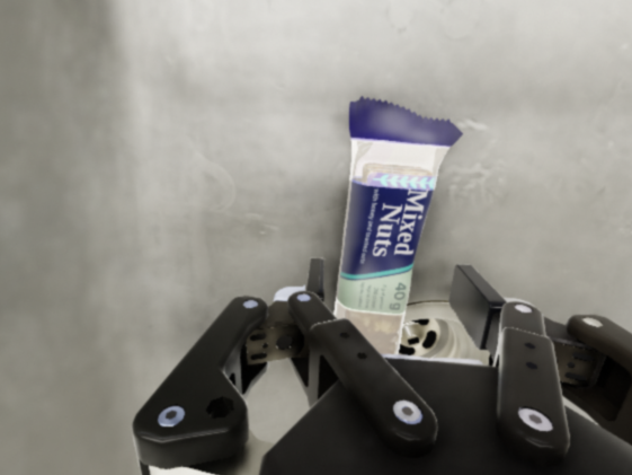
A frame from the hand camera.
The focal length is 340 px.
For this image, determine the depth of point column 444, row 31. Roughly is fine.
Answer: 14 cm
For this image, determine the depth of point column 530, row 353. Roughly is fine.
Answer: 9 cm
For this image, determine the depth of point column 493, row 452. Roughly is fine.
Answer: 7 cm
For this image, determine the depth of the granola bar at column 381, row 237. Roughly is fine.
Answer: 15 cm
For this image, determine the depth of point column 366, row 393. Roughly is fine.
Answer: 7 cm
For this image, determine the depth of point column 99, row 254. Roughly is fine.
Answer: 15 cm
